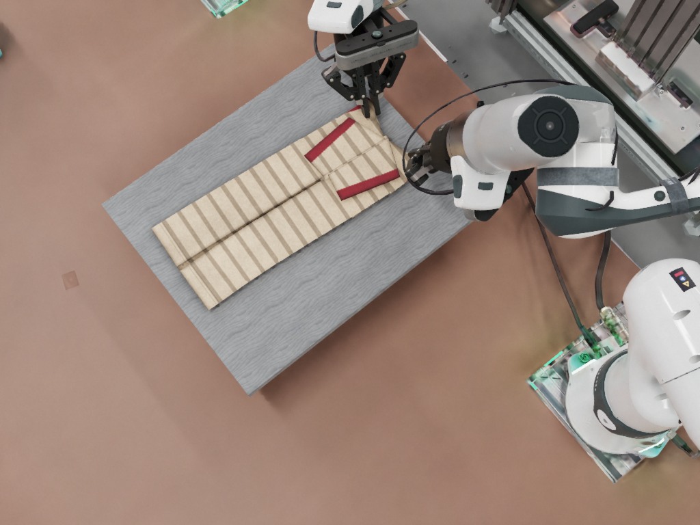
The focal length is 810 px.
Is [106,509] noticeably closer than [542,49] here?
Yes

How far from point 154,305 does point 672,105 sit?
1.49 meters

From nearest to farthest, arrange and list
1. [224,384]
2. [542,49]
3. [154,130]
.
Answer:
[224,384] → [154,130] → [542,49]

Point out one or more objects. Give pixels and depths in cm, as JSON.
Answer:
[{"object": "board", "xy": [243, 331], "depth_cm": 119.2}]

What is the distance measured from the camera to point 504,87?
2.26 meters

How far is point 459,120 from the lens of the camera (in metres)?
1.04

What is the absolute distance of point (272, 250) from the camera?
1.22 metres

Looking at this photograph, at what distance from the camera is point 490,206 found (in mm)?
1066

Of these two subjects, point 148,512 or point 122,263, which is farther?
point 122,263

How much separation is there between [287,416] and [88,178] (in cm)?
52.1

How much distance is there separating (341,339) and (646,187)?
1.25m

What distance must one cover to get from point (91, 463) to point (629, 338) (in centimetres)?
79.3

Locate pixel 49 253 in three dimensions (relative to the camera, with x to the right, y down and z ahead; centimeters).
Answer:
(-48.8, -1.4, 132.2)

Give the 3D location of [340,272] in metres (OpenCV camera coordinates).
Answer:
(-0.014, 0.015, 1.221)

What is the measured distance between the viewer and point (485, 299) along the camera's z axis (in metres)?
1.30

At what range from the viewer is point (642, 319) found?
3.017 feet

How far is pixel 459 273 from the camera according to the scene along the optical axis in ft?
4.33

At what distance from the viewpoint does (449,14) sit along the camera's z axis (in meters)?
2.33
